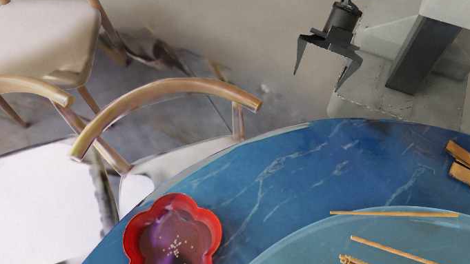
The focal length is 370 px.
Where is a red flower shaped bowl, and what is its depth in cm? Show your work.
Location: (179, 234)
Endpoints: (122, 246), (220, 240)
Apparent size = √((220 − 122)² + (246 − 240)²) = 98 px
Real size ≈ 18.2 cm
Distance from the camera = focal length × real size / apparent size = 370 × 18.2 / 98 = 68.7 cm
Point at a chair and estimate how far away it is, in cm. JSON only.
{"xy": [148, 169], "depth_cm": 115.0}
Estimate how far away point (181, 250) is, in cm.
71.2
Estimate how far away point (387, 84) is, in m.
1.509
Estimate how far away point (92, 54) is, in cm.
141.2
